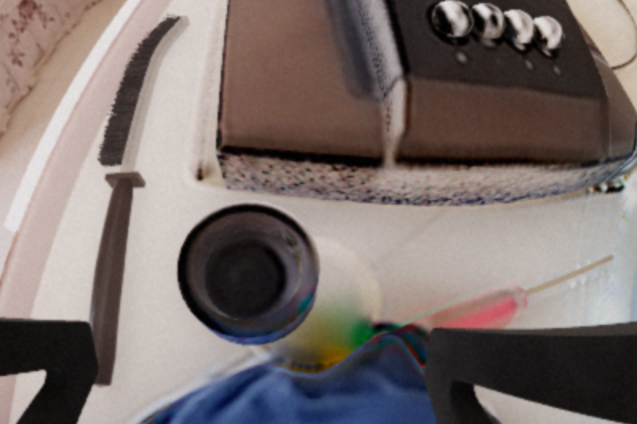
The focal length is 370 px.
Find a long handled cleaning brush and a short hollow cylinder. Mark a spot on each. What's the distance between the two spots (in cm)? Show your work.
Long handled cleaning brush: pixel (143, 66), depth ≈ 20.0 cm
Short hollow cylinder: pixel (248, 277), depth ≈ 14.4 cm
Gap in the image plane ≈ 13.1 cm
Depth gap = 20.0 - 14.4 = 5.6 cm
Total distance = √(gap in the image plane² + depth gap²) = √(13.1² + 5.6²) = 14.2 cm
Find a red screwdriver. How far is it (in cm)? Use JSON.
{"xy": [482, 306], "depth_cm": 12.8}
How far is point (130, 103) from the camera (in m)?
0.186
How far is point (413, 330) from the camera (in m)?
0.126
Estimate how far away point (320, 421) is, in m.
0.098
